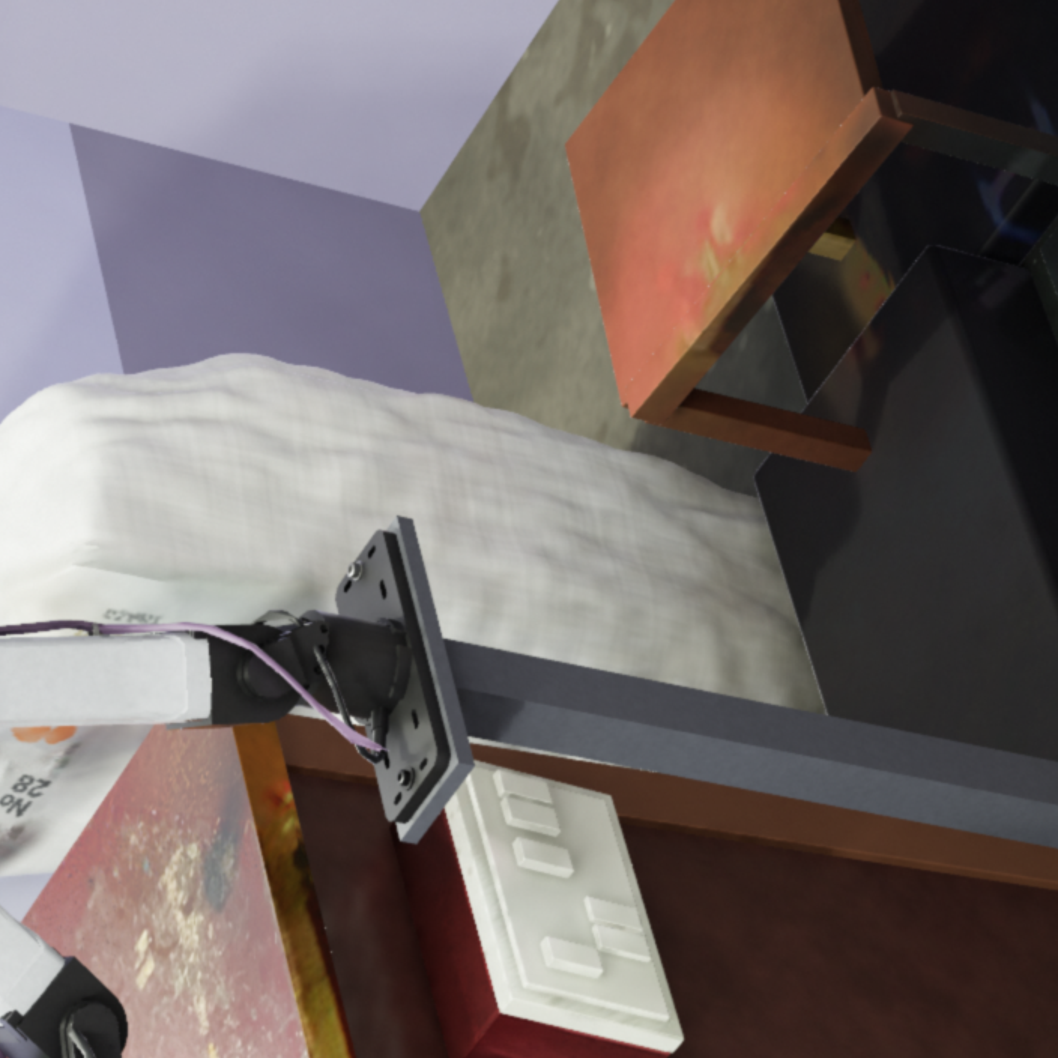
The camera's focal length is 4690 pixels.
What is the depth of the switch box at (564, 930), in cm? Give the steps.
True span ≈ 15.9 cm
Edges: (426, 972), (644, 906)
Span in pixels = √((644 − 426)² + (972 − 906)²) = 228 px
Distance from the camera = focal length × true span ÷ span in pixels = 4690 × 15.9 ÷ 228 = 327.1 cm
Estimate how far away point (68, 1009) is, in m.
2.84
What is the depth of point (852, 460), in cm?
430.7
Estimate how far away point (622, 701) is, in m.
3.07
